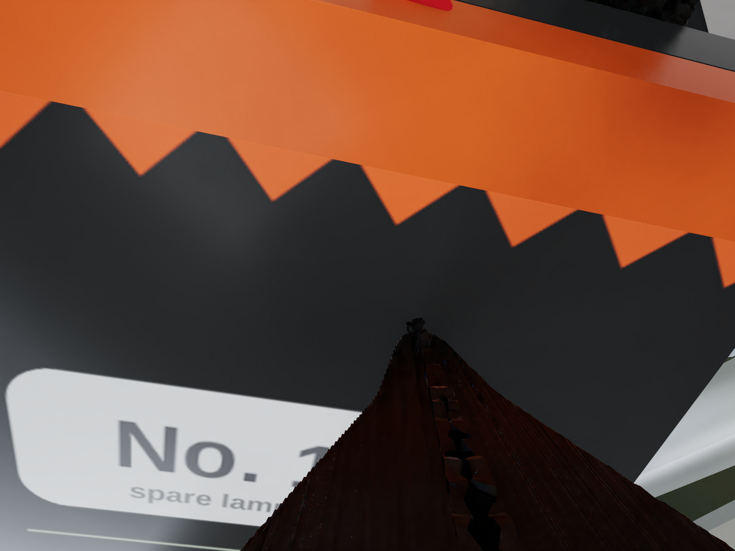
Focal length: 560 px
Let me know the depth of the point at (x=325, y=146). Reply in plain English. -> Its depth is about 9.3 cm.
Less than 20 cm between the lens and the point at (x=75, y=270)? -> Yes
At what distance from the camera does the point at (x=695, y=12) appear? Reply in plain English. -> Around 17.4 cm.
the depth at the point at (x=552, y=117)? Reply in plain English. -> Close to 9.1 cm.
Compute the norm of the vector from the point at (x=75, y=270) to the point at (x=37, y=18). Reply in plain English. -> About 4.4 cm.
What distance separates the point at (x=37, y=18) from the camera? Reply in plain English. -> 8.1 cm, roughly.
